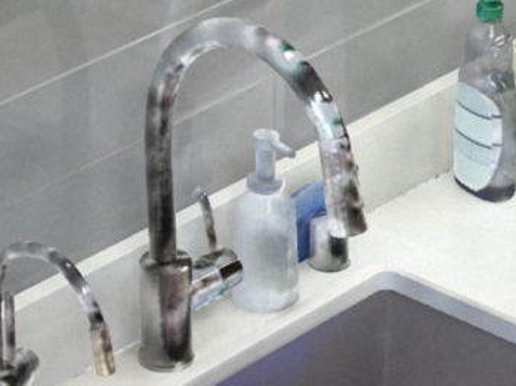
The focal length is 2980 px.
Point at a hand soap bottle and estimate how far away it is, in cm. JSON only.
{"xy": [274, 281], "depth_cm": 293.8}
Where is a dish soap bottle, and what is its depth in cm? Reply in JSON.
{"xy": [481, 123], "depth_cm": 313.9}
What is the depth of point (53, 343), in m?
2.799
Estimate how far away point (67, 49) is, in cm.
272.0
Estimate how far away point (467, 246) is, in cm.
309.1
